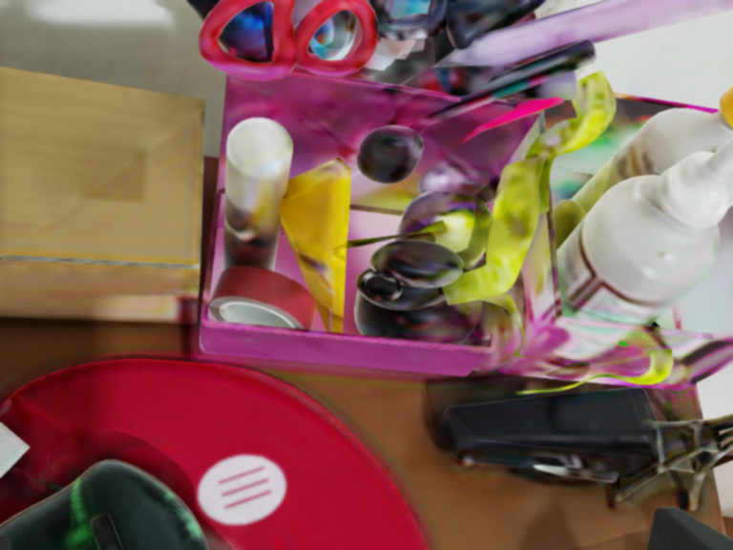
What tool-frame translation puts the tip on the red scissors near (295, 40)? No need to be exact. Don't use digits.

Left one centimetre, up five centimetres, forward fifteen centimetres.

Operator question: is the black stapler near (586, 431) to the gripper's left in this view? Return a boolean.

False

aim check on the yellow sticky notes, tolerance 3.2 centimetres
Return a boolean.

True

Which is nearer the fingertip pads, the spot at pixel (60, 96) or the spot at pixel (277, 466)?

The spot at pixel (277, 466).

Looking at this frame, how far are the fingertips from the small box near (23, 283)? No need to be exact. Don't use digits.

Nineteen centimetres.

